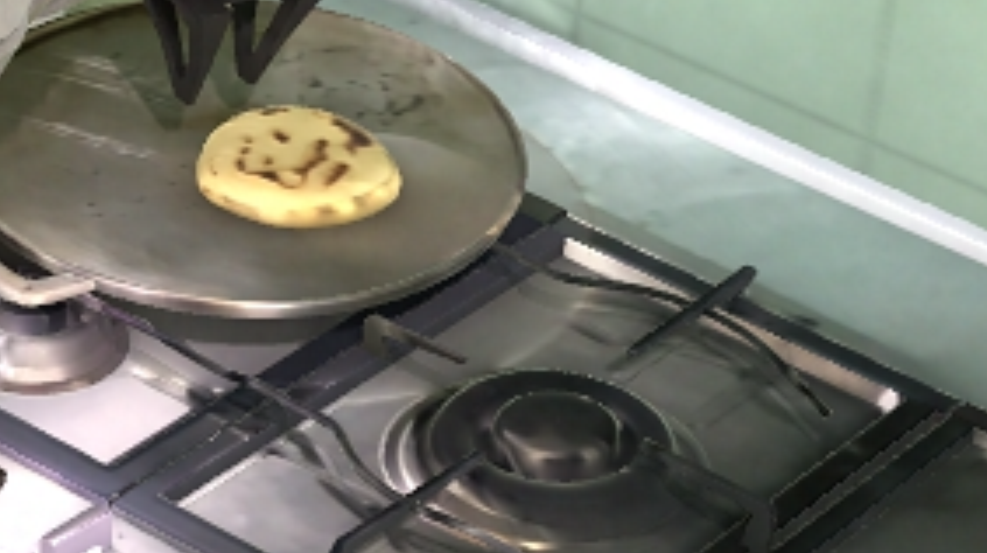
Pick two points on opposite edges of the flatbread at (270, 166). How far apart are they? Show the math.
Physical size: about 10.6 cm
Edge pixels: (196, 166), (394, 166)
Size in the image = 394 - 196 = 198 px
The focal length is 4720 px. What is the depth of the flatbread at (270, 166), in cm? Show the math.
Distance = focal length * physical size / size in the image = 4720 * 10.6 / 198 = 252.7 cm
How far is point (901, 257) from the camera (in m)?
2.59
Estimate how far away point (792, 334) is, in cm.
250.3
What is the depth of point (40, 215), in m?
2.48
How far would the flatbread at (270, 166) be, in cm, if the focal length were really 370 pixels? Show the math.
Distance = focal length * physical size / size in the image = 370 * 10.6 / 198 = 19.8 cm
